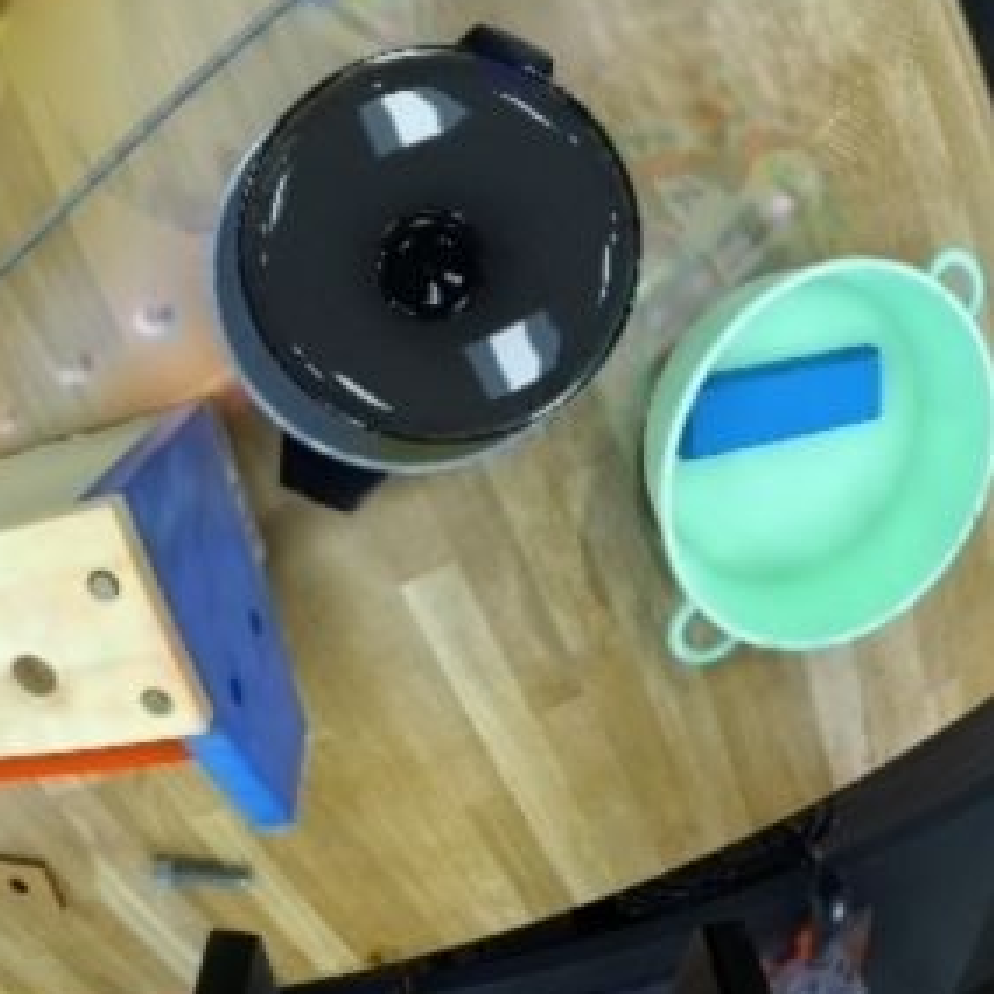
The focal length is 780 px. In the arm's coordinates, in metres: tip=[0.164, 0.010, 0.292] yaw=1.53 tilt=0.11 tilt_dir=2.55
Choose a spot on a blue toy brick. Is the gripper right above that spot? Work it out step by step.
Blue toy brick: at (855, 397)
Spot straight below the gripper: (420, 464)
Offset right in the picture ≈ 0.180 m
Offset up in the picture ≈ 0.029 m
Picture right, in the arm's axes = (cos(yaw), sin(yaw)) = (cos(1.53), sin(1.53)) = (0.041, 0.999)
Picture up, in the arm's axes = (-sin(yaw), cos(yaw)) = (-0.999, 0.041)
Move = offset right × picture right + offset up × picture up = 0.180 × (0.041, 0.999) + 0.029 × (-0.999, 0.041) = (-0.022, 0.181) m
Target = tip + move = (0.164, 0.010) + (-0.022, 0.181) = (0.142, 0.191) m
Length of the move = √((-0.022)² + 0.181²) = 0.182 m
Lined up (within 0.02 m)? 0.182 ≥ 0.02, so no
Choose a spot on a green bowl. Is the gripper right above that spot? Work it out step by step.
Green bowl: at (729, 537)
Spot straight below the gripper: (420, 464)
Offset right in the picture ≈ 0.135 m
Offset up in the picture ≈ -0.037 m
Picture right, in the arm's axes = (cos(yaw), sin(yaw)) = (cos(1.53), sin(1.53)) = (0.041, 0.999)
Picture up, in the arm's axes = (-sin(yaw), cos(yaw)) = (-0.999, 0.041)
Move = offset right × picture right + offset up × picture up = 0.135 × (0.041, 0.999) + (-0.037) × (-0.999, 0.041) = (0.042, 0.133) m
Target = tip + move = (0.164, 0.010) + (0.042, 0.133) = (0.206, 0.143) m
Length of the move = √(0.042² + 0.133²) = 0.139 m
Lined up (within 0.02 m)? 0.139 ≥ 0.02, so no
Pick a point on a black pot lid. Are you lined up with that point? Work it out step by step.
Black pot lid: at (439, 250)
Spot straight below the gripper: (420, 464)
Offset right in the picture ≈ 0.001 m
Offset up in the picture ≈ 0.088 m
Picture right, in the arm's axes = (cos(yaw), sin(yaw)) = (cos(1.53), sin(1.53)) = (0.041, 0.999)
Picture up, in the arm's axes = (-sin(yaw), cos(yaw)) = (-0.999, 0.041)
Move = offset right × picture right + offset up × picture up = 0.001 × (0.041, 0.999) + 0.088 × (-0.999, 0.041) = (-0.088, 0.005) m
Target = tip + move = (0.164, 0.010) + (-0.088, 0.005) = (0.076, 0.015) m
Length of the move = √((-0.088)² + 0.005²) = 0.088 m
Lined up (within 0.02 m)? 0.088 ≥ 0.02, so no
